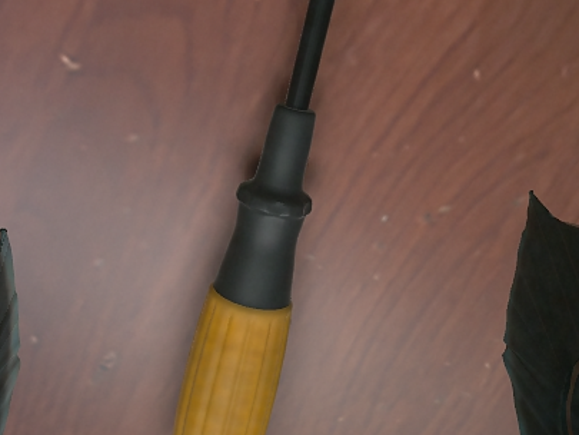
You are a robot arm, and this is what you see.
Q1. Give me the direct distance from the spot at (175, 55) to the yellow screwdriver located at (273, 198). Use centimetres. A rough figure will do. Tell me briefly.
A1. Somewhere around 4 cm.

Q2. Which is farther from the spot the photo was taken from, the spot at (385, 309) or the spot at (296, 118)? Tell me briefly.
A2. I think the spot at (385, 309).

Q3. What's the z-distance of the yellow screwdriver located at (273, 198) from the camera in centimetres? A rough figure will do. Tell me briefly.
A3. Looks like 18 cm.

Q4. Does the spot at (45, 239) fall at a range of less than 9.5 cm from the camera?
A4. No.

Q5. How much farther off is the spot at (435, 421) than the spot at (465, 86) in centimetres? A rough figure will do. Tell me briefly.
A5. The spot at (435, 421) is farther by 3 cm.

